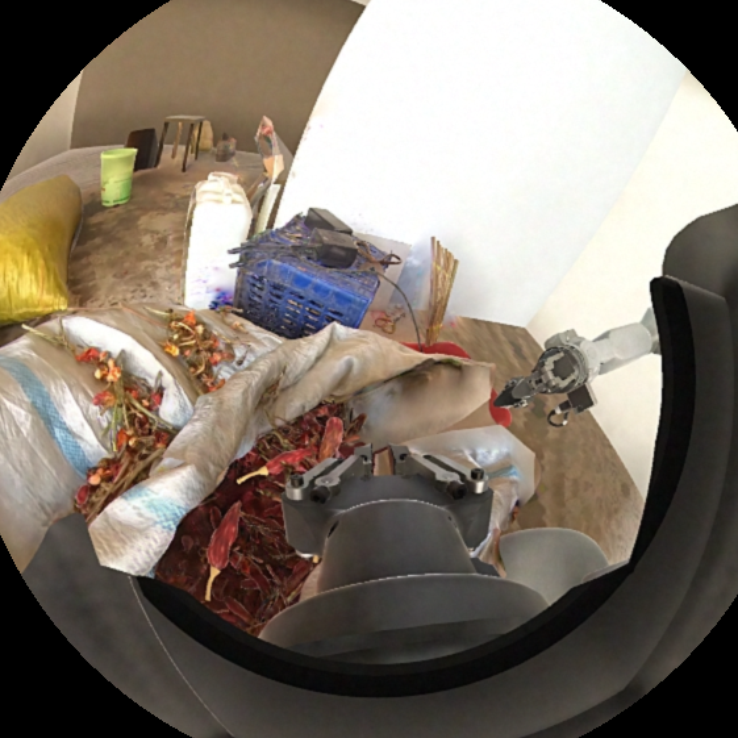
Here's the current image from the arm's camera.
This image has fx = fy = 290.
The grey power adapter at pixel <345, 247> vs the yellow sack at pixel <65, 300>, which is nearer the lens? The grey power adapter is closer to the camera.
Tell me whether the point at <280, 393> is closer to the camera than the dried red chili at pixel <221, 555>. no
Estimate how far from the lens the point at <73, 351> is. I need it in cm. Close to 18.9 centimetres.
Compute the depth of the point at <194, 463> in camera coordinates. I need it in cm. It's about 18.6 centimetres away.
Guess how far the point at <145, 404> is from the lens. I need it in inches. The camera is 9.3 inches from the point at <145, 404>.
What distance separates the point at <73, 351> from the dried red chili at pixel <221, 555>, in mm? Close to 257 millimetres.
